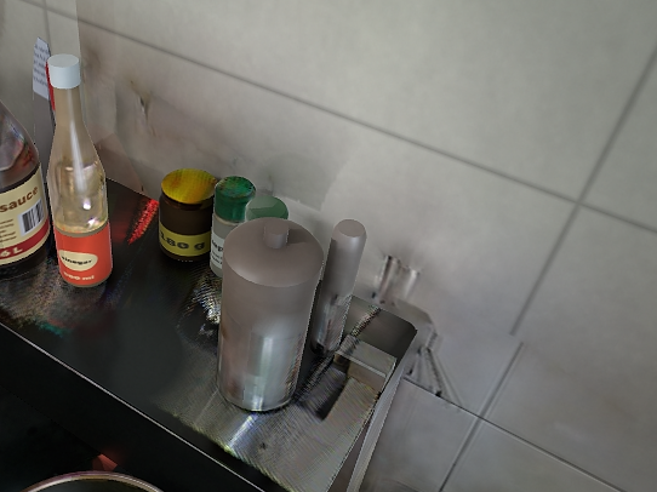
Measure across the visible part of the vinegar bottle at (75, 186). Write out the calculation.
Real span ≈ 5.3 cm
Edges: (48, 190), (105, 182)
Apparent span = √((105 - 48)² + (190 - 182)²) = 58 px
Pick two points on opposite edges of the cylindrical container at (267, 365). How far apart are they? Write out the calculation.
Real span ≈ 7.5 cm
Edges: (220, 311), (310, 316)
Apparent span = √((310 - 220)² + (316 - 311)²) = 90 px
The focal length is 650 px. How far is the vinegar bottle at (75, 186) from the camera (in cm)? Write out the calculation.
Depth = focal length · real span / apparent span = 650 · 5.3 / 58 = 59.4 cm
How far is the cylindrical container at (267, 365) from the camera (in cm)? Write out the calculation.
Depth = focal length · real span / apparent span = 650 · 7.5 / 90 = 54.2 cm
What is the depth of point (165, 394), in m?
0.601
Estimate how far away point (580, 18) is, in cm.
46.2
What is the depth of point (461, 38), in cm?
51.3
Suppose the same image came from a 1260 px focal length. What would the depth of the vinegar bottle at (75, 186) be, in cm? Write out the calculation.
Depth = focal length · real span / apparent span = 1260 · 5.3 / 58 = 115.1 cm
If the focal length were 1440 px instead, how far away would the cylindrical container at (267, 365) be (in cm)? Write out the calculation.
Depth = focal length · real span / apparent span = 1440 · 7.5 / 90 = 120.0 cm
